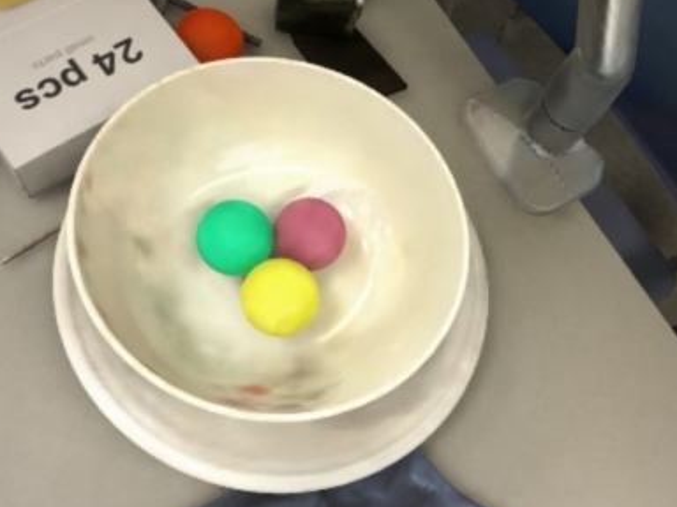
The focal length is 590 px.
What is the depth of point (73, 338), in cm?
27.1
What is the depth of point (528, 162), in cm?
38.9
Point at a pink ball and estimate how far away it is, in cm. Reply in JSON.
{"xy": [309, 231], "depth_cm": 29.3}
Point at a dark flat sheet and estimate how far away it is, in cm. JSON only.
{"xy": [319, 16], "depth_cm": 38.5}
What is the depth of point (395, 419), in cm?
29.6
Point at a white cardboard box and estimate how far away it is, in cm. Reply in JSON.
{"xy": [43, 30], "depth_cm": 32.5}
